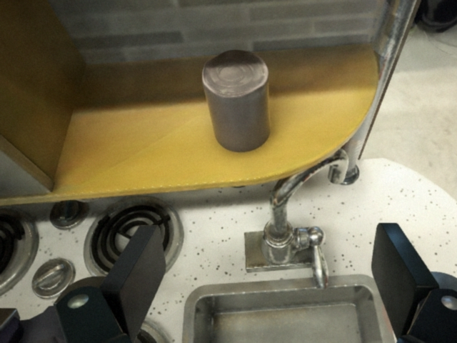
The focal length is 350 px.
fingertip distance (the tap lever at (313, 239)): 29.8 cm.
shift to point the jaws at the hob knob at (53, 280): Left: 28.3 cm, down: 23.1 cm.
the point at (156, 20) horizontal side vs hand: Left.
